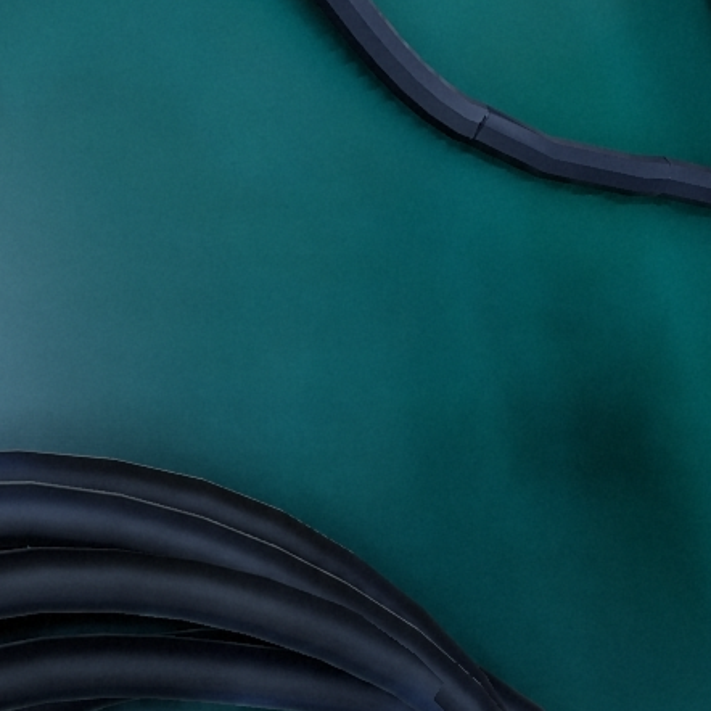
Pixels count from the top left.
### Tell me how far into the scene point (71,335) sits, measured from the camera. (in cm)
13.9 centimeters.

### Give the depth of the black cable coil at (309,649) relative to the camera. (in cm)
12.2 centimeters.

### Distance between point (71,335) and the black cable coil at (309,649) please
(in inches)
1.9 inches.

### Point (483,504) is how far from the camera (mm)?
160 millimeters.

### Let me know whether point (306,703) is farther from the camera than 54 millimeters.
Yes.

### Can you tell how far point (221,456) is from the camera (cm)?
14.4 centimeters.

